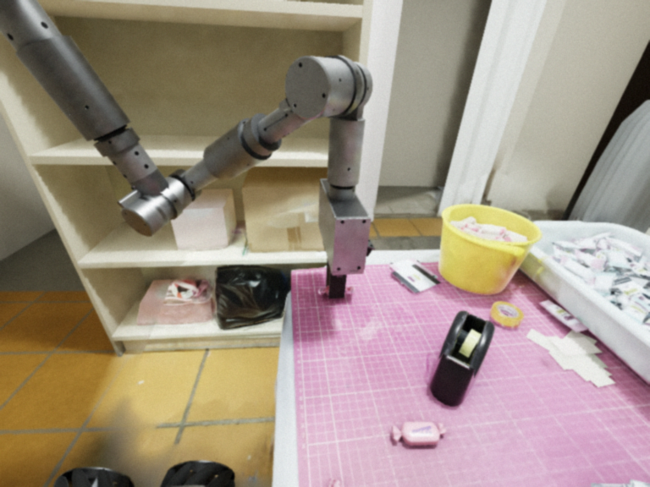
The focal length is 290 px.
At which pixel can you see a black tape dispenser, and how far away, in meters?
(446, 385), 0.340 meters

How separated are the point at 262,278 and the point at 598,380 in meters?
0.99

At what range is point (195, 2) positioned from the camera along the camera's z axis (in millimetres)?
680

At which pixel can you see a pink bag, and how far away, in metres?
(168, 303), 1.167 metres

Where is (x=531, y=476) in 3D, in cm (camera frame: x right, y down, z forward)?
(20.2, 22.8, 28.8)

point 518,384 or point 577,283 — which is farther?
point 577,283

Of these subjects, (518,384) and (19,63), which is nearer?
(518,384)

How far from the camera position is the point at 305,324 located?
0.45m

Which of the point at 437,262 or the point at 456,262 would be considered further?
the point at 437,262

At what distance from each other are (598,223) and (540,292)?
10.12 inches

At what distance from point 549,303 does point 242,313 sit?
0.98m

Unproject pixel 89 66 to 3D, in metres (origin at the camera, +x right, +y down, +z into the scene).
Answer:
(-0.315, -0.237, 0.394)

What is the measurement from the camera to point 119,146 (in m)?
0.43

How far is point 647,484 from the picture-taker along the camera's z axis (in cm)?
24.5

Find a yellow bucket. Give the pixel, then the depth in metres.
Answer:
[465,265], 0.503 metres

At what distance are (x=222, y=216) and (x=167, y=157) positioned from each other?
0.862 feet

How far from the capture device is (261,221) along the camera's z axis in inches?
40.40

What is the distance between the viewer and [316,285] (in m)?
0.53

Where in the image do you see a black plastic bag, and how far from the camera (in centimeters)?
(234, 287), 112.2 centimeters

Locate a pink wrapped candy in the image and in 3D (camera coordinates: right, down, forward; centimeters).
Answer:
[421,432], at (10.1, 19.7, 30.8)

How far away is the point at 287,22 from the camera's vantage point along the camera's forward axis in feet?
2.76

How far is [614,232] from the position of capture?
2.055ft
